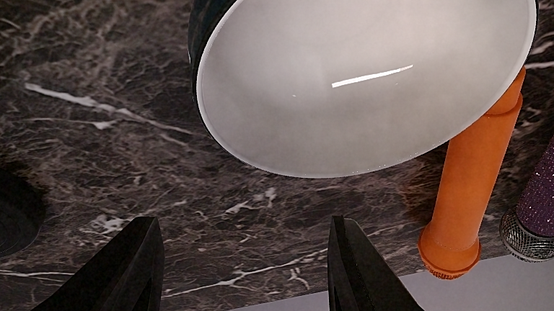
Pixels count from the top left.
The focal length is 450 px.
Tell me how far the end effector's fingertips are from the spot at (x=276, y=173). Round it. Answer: 3 inches
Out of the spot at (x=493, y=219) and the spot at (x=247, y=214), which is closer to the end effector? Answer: the spot at (x=247, y=214)
